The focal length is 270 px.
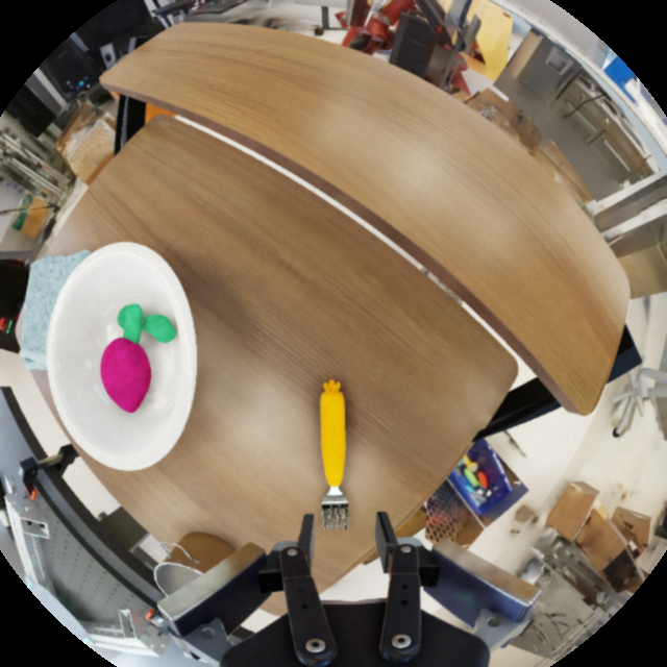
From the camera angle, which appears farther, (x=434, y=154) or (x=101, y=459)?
(x=101, y=459)

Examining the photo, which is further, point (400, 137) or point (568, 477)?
point (568, 477)

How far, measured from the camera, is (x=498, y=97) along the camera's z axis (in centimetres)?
84.2

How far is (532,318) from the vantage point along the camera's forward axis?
0.429 ft

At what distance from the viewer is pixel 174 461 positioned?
239mm

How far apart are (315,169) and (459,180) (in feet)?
0.282

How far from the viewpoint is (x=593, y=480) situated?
0.906 meters

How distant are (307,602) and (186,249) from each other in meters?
0.306

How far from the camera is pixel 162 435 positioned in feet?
0.578

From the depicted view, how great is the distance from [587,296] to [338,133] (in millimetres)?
200

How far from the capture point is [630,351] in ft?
0.402

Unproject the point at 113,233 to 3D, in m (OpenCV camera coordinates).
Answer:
(-0.284, -0.128, 0.256)

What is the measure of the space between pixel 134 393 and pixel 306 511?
0.678 feet

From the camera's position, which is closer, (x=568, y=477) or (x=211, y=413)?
(x=211, y=413)

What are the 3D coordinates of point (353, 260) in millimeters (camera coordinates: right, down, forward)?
(20, -71, 258)

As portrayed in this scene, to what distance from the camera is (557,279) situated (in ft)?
0.437

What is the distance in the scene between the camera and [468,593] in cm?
6.6
